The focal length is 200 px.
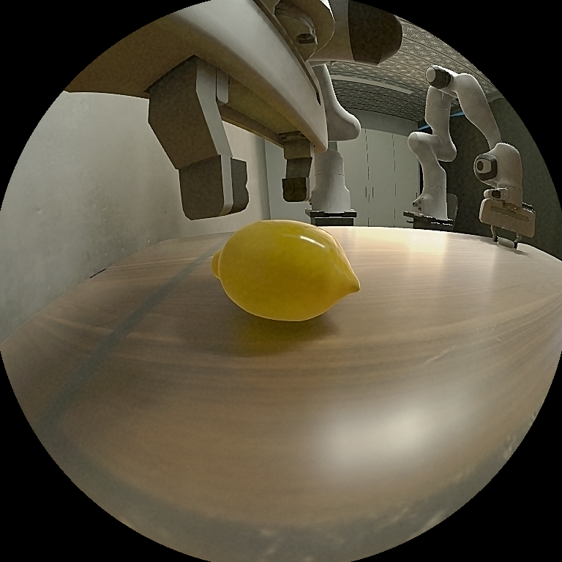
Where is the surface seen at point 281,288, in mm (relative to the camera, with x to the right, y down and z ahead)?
(0, 3, 87)

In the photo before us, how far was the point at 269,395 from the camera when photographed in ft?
0.230

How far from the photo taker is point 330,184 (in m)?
0.619

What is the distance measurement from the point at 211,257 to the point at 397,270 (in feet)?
0.752

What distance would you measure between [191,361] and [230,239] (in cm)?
6.7

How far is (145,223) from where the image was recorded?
15.61 inches

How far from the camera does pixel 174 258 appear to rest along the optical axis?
0.906 ft

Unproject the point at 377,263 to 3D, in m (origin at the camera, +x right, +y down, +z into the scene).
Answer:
(0.106, -0.019, 0.200)

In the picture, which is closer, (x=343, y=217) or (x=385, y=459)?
(x=385, y=459)

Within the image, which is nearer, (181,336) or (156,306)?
(181,336)

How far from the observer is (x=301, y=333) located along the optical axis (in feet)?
0.348

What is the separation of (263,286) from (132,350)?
9.1 cm

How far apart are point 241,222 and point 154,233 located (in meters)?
0.899

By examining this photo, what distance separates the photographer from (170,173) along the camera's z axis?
0.476 metres

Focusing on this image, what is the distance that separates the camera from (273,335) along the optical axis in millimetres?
106

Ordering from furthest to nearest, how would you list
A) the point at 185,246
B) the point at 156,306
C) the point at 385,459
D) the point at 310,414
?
the point at 185,246 → the point at 156,306 → the point at 310,414 → the point at 385,459

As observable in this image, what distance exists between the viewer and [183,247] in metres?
0.346

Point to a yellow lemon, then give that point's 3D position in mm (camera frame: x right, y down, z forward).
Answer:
(285, 256), at (2, -11, 85)
